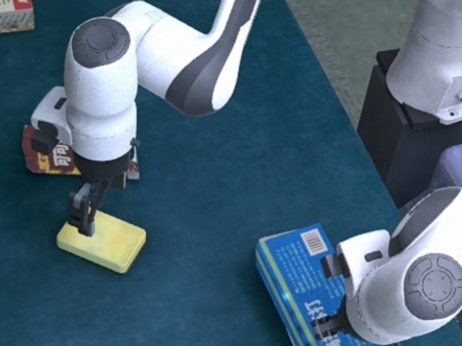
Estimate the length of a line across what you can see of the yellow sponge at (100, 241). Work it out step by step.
Physical span: about 7.7 cm
Edges: (91, 263), (111, 215)
Span in pixels = sqrt((111 - 91)^2 + (263 - 215)^2) = 52 px
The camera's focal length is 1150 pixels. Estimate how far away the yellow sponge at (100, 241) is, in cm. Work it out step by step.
Distance = focal length * physical span / span in pixels = 1150 * 7.7 / 52 = 170.3 cm
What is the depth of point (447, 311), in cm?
119.4
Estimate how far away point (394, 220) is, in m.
1.787
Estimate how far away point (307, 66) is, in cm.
197.1
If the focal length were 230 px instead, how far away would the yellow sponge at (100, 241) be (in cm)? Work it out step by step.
Distance = focal length * physical span / span in pixels = 230 * 7.7 / 52 = 34.1 cm
